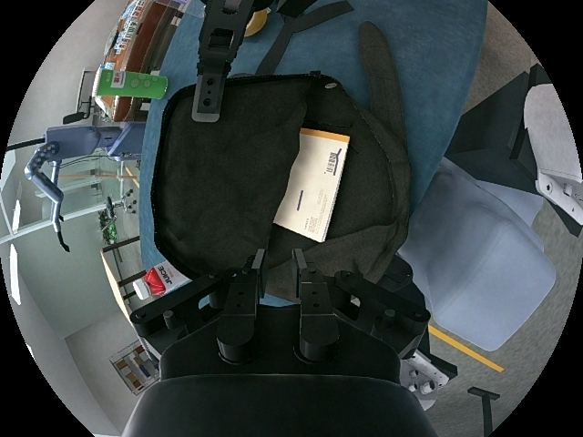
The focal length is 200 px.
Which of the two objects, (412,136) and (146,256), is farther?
(146,256)

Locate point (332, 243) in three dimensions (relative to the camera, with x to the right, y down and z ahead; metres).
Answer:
(0.058, 0.036, 0.283)

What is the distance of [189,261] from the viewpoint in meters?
0.223

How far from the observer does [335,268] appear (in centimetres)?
28.3

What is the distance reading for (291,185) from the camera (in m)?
0.283

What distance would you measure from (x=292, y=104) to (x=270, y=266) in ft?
0.883

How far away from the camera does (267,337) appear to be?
63 millimetres

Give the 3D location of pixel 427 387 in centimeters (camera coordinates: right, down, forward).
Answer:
(22.6, 28.0, 19.6)

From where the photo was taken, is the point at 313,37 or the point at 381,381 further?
the point at 313,37

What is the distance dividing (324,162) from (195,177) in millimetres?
158

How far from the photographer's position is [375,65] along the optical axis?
0.191 metres

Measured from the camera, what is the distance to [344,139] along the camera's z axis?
23.0cm

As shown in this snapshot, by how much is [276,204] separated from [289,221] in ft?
0.177

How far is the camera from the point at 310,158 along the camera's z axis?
26.0 centimetres

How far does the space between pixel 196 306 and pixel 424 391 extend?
383 millimetres

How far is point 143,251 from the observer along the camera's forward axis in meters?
0.684

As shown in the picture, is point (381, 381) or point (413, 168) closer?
point (381, 381)
